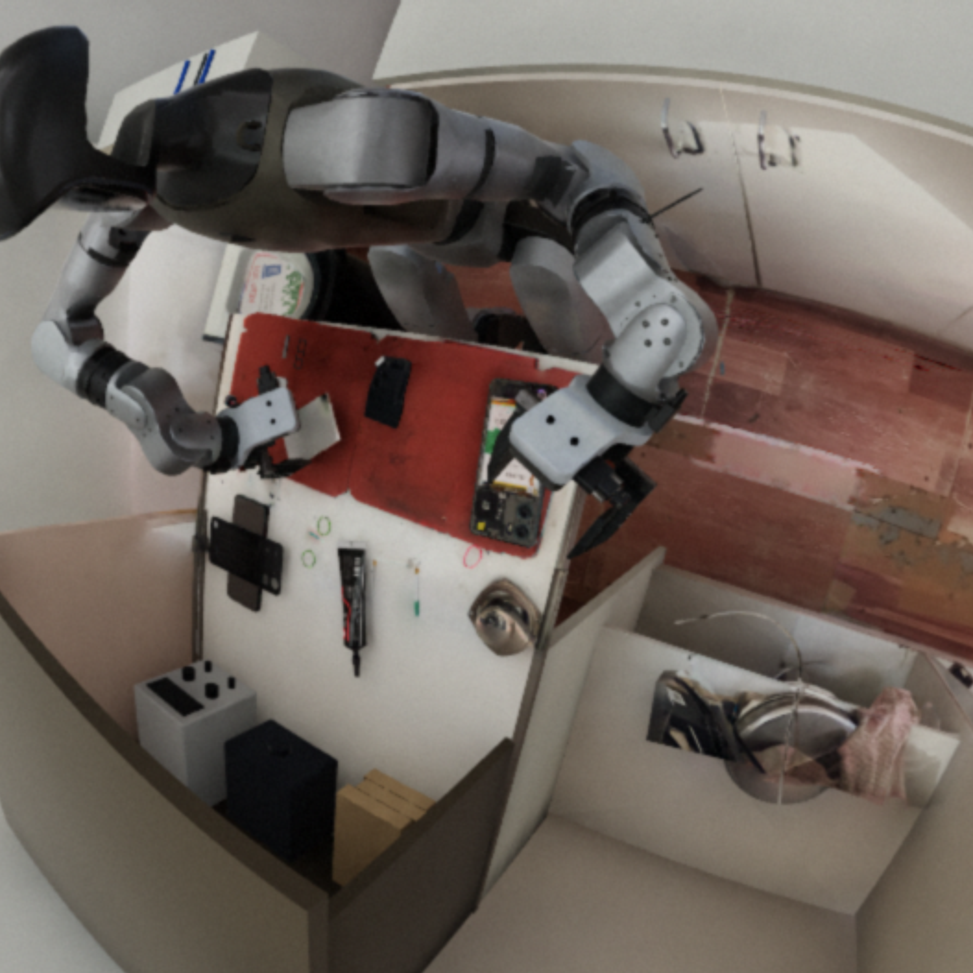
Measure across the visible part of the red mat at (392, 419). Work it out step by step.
Physical size ~ 19.9 cm
Edges: (374, 507), (410, 338)
Size in the image = sqrt((410 - 374)**2 + (507 - 338)**2) = 173 px
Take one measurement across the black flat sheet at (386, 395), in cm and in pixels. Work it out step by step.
Physical size ~ 7.7 cm
Edges: (381, 422), (394, 356)
Size in the image = sqrt((394 - 381)**2 + (422 - 356)**2) = 67 px
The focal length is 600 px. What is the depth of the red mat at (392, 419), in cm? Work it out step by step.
Distance from the camera = focal length * physical size / size in the image = 600 * 19.9 / 173 = 69.0 cm
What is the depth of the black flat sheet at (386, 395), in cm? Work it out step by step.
Distance from the camera = focal length * physical size / size in the image = 600 * 7.7 / 67 = 69.0 cm
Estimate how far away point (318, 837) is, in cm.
76.1
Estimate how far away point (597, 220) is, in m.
0.365
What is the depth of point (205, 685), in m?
0.764
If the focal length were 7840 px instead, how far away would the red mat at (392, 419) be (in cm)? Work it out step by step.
Distance from the camera = focal length * physical size / size in the image = 7840 * 19.9 / 173 = 901.8 cm
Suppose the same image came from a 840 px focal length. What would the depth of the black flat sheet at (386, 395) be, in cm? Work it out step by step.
Distance from the camera = focal length * physical size / size in the image = 840 * 7.7 / 67 = 96.5 cm
